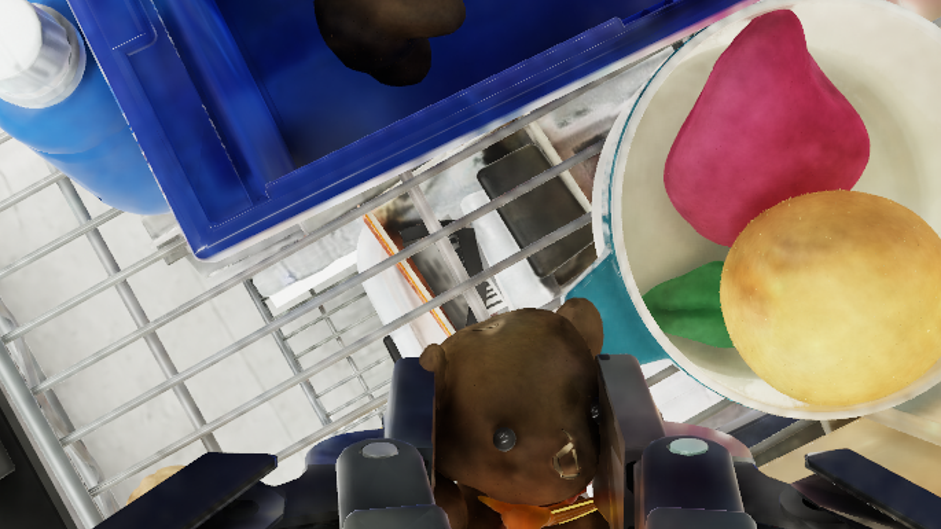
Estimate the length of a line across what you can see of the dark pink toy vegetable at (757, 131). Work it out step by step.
Actual span ≈ 6.1 cm
Endpoints: (665, 189), (833, 84)
Span in pixels = √((833 − 665)² + (189 − 84)²) = 198 px
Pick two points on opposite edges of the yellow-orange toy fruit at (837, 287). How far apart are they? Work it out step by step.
Actual span ≈ 6.1 cm
Endpoints: (806, 194), (874, 399)
Span in pixels = √((874 − 806)² + (399 − 194)²) = 216 px
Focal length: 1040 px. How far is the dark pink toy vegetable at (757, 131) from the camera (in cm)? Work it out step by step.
Depth = focal length × actual span ÷ span in pixels = 1040 × 6.1 ÷ 198 = 32.0 cm
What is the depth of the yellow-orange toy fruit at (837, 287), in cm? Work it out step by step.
Depth = focal length × actual span ÷ span in pixels = 1040 × 6.1 ÷ 216 = 29.4 cm
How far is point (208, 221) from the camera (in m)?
0.22
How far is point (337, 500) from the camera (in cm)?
14.0
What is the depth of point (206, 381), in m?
1.08
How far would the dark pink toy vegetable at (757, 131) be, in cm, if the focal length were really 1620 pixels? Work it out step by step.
Depth = focal length × actual span ÷ span in pixels = 1620 × 6.1 ÷ 198 = 49.9 cm
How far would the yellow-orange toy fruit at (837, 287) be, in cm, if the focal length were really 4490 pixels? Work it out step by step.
Depth = focal length × actual span ÷ span in pixels = 4490 × 6.1 ÷ 216 = 126.8 cm
